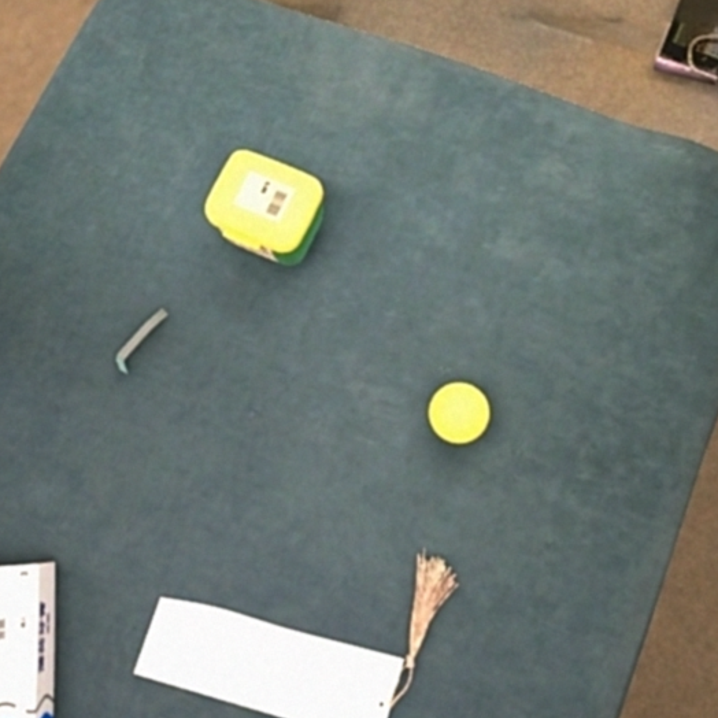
Question: Find the distance between the white bookmark at 319,674 and the camera.
A. 68 cm
B. 41 cm
Answer: A.

Question: Measure the straight-line distance from the yellow ball at 467,421 to the green box at 252,187.
A. 27 cm
B. 13 cm
C. 58 cm
Answer: A.

Question: What distance is the yellow ball at 467,421 from the camera at?
A. 67 cm
B. 37 cm
C. 122 cm
Answer: A.

Question: What distance is the green box at 252,187 from the camera at?
A. 147 cm
B. 71 cm
C. 34 cm
D. 302 cm
Answer: B.

